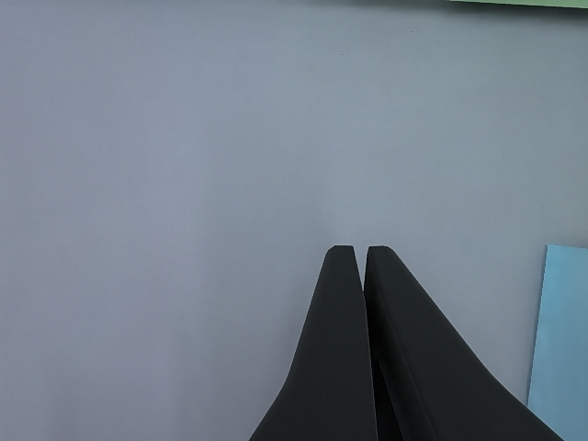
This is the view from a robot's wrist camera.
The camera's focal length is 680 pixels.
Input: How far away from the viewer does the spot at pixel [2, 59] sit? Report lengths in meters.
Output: Close to 0.164 meters.
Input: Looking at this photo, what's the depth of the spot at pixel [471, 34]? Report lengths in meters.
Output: It's 0.163 meters away.
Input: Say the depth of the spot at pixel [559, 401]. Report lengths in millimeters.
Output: Depth: 159 millimeters.
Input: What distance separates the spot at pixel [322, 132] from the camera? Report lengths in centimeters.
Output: 16.3 centimeters from the camera.
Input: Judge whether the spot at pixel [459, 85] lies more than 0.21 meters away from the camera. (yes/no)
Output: No.
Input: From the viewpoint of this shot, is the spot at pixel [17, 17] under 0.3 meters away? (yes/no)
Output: Yes.
